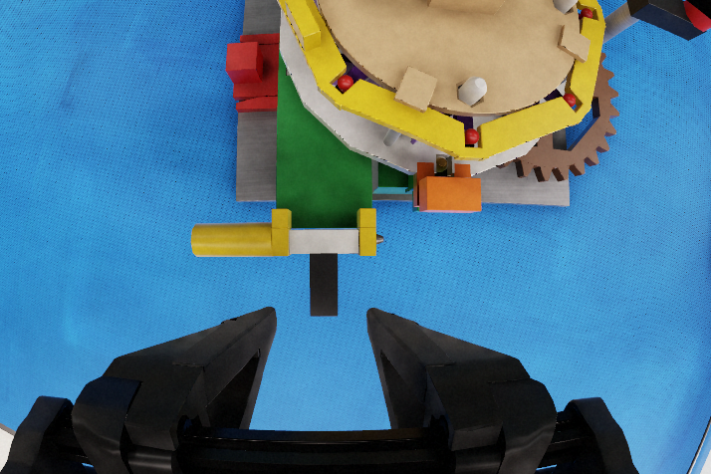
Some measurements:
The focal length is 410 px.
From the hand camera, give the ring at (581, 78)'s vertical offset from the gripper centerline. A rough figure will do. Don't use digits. Up: ten centimetres
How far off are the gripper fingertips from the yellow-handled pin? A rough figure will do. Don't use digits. Five centimetres
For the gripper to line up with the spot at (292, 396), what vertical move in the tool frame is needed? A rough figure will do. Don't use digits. Down: ten centimetres
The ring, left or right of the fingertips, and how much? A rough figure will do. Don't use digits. Right: eleven centimetres
